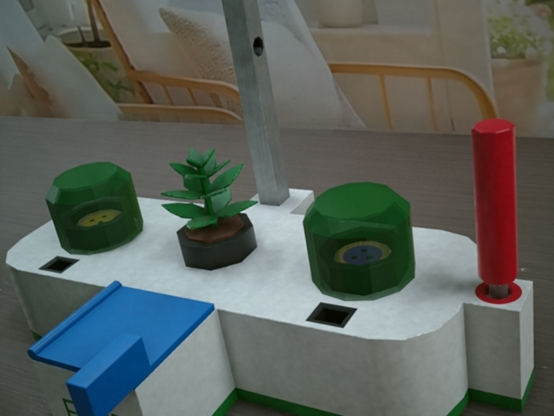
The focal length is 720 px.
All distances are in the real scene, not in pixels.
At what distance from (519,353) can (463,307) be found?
0.036 m

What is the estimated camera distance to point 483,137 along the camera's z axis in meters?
0.325

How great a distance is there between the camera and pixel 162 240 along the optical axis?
0.481 metres

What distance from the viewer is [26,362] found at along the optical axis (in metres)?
0.493

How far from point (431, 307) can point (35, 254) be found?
27.6 cm

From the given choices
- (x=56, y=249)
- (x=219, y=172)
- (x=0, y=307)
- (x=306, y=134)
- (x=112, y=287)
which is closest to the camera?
(x=112, y=287)

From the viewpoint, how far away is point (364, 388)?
36.6 centimetres

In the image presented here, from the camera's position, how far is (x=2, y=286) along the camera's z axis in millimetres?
598

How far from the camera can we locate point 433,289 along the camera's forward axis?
378mm

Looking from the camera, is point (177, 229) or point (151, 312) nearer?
point (151, 312)

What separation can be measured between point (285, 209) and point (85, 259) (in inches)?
5.40

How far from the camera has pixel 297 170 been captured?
71.9 cm

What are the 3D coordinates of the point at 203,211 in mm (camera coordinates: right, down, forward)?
(-45, 2, 447)

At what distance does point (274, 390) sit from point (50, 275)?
0.166 meters

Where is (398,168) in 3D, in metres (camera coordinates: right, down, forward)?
(0.115, -0.038, 0.685)

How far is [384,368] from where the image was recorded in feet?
1.166

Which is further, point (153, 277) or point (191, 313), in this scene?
point (153, 277)

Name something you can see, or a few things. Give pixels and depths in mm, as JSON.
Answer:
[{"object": "red handle", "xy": [498, 183], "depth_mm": 332}, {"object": "potted plant", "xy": [216, 240], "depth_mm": 432}, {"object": "dome", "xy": [379, 232], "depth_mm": 363}]
